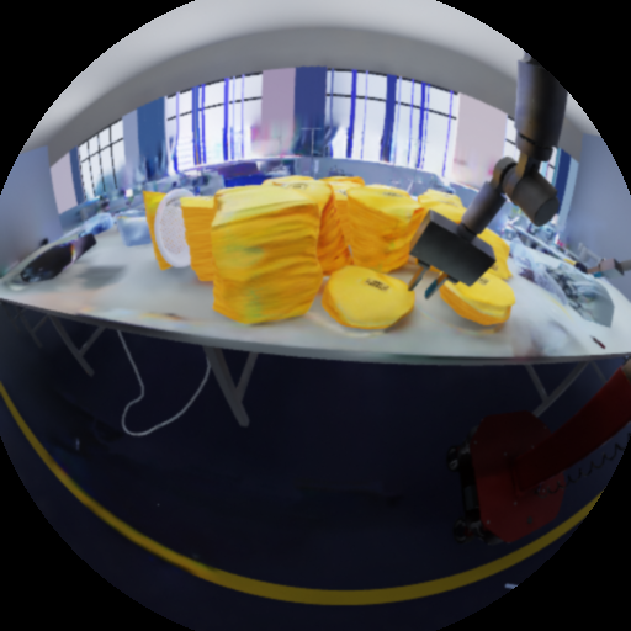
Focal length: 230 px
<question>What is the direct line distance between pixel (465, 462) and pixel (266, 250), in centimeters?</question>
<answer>approx. 97.4 centimeters</answer>
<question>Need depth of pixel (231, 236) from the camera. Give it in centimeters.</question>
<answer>approx. 33.3 centimeters</answer>
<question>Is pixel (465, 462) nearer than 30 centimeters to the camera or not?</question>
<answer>no</answer>
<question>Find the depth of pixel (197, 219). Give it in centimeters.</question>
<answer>approx. 46.3 centimeters</answer>
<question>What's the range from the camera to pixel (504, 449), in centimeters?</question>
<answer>approx. 56.7 centimeters</answer>
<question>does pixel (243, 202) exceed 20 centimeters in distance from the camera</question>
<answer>yes</answer>
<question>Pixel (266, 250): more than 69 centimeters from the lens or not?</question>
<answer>no</answer>
